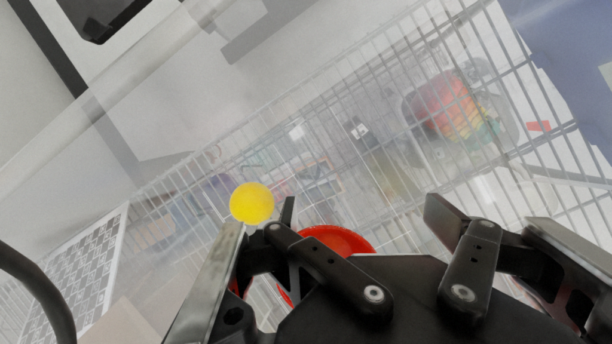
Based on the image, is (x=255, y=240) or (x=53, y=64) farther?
(x=53, y=64)

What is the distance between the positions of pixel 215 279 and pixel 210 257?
13 mm

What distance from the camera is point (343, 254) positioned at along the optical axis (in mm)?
383

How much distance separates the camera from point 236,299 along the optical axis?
0.073 meters

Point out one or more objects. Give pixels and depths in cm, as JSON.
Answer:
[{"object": "yellow ball", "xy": [256, 209], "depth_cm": 32.7}]

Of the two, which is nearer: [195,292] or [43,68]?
[195,292]

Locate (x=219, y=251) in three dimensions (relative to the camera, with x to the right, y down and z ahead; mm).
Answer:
(-34, 32, 92)

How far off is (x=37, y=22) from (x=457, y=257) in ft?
5.985

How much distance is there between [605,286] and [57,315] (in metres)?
0.188

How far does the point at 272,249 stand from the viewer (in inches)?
4.30

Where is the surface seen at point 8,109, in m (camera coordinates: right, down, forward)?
(-1.063, -0.223, 0.820)

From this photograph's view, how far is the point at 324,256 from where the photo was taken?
0.084 meters

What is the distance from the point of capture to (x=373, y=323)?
0.210 feet

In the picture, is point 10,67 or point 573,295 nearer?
point 573,295

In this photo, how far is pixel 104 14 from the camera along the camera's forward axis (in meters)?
0.330

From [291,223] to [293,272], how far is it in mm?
32

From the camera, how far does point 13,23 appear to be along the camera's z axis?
0.993 m

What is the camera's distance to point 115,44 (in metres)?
1.101
